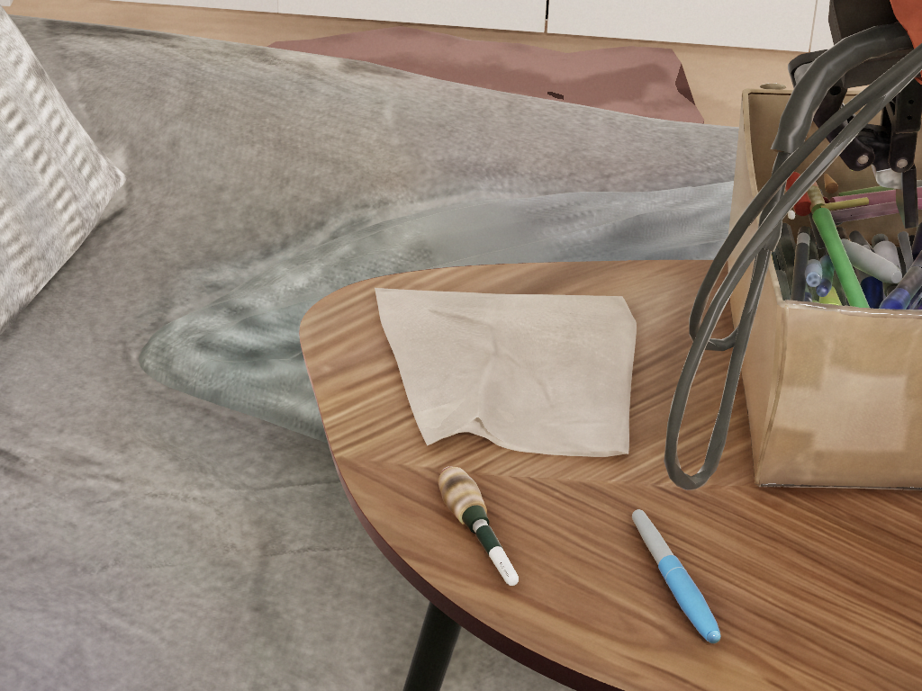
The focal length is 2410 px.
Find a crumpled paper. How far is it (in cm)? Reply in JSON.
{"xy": [575, 402], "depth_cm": 125.6}
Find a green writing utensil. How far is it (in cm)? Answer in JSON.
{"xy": [819, 218], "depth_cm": 131.4}
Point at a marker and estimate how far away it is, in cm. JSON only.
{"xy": [651, 531], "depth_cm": 116.4}
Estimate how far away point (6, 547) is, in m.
1.81
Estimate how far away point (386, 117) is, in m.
2.36
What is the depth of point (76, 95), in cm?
234.3
